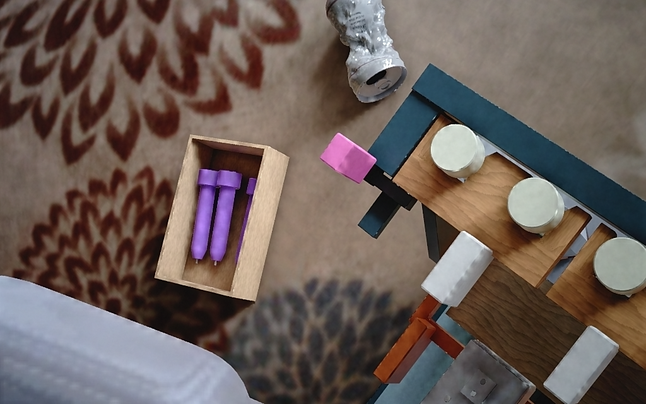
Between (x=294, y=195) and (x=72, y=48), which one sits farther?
(x=72, y=48)

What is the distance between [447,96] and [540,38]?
1.217 feet

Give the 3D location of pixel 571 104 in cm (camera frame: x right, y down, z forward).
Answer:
(22.1, -8.7, 73.0)

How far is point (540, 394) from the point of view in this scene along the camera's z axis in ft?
2.21

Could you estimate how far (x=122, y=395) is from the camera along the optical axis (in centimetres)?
33.7

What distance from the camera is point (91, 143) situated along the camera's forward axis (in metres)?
0.95

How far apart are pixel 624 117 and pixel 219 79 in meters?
0.42

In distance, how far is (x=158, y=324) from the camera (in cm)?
86.6

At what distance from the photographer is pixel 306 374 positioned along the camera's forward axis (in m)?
0.79

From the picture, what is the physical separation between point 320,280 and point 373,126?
0.16 meters

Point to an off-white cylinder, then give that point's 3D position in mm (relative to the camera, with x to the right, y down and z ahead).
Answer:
(530, 204), at (97, 1, 381)

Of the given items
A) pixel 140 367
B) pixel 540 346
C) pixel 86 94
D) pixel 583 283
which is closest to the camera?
pixel 140 367

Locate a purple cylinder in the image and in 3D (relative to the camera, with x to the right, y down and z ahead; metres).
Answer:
(207, 184), at (-0.118, -0.018, 0.843)

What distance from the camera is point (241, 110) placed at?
0.88 m

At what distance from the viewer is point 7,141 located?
101.1cm

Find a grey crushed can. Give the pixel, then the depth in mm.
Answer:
(373,59), 766 mm

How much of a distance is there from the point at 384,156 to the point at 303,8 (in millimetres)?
475

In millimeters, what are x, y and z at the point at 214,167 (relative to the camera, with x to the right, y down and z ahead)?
(-115, -36, 870)

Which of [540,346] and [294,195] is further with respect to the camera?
[294,195]

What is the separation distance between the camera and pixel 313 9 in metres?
0.86
